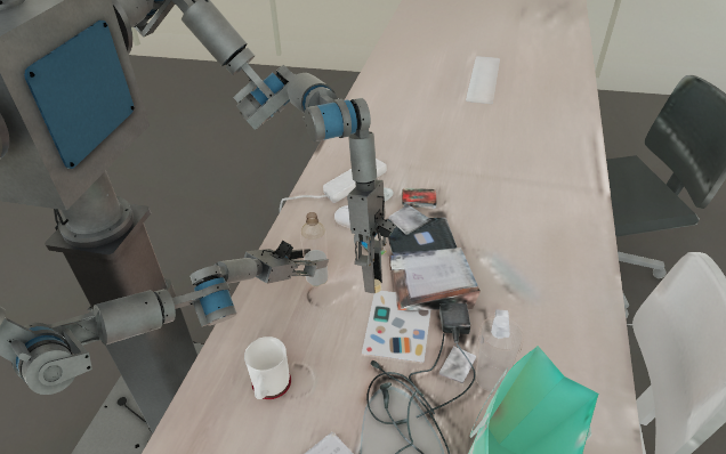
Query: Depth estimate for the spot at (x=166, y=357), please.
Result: 1.30 metres.
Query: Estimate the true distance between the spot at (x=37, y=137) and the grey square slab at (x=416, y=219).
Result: 1.03 metres.
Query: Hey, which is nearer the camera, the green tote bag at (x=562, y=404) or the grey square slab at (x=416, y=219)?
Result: The green tote bag.
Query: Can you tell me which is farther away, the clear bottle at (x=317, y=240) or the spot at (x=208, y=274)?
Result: The clear bottle at (x=317, y=240).
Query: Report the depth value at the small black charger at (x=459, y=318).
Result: 1.32 metres.
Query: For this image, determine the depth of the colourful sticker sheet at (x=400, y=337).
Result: 1.32 metres.
